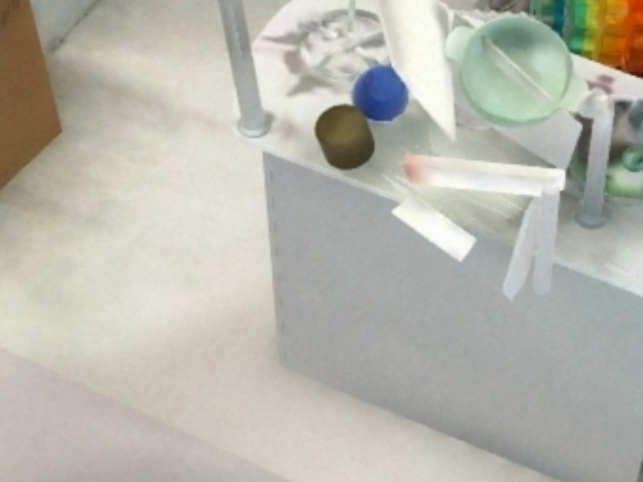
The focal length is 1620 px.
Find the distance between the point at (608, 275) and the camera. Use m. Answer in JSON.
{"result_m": 1.70}
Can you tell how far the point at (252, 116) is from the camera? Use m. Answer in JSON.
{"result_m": 1.81}
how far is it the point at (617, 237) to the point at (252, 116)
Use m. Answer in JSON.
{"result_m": 0.42}
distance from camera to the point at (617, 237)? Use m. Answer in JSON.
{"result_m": 1.73}
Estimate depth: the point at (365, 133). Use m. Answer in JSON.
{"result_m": 1.77}
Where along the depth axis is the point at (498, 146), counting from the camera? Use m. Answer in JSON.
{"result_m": 1.82}
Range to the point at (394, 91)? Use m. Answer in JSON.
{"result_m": 1.76}
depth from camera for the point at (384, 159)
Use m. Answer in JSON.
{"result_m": 1.81}
